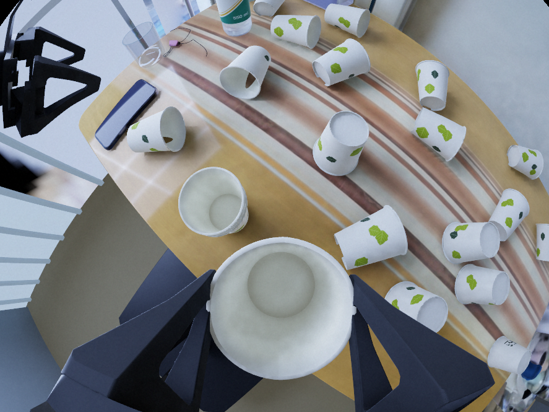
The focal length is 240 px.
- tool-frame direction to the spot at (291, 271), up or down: down
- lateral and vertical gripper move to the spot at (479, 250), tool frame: right 0.277 m; down 0.081 m
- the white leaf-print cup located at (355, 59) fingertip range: 0.381 m
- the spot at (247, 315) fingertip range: 0.057 m
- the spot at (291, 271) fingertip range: 0.067 m
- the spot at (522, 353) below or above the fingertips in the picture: below
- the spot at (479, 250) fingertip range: 0.312 m
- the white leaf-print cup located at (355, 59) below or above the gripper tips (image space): above
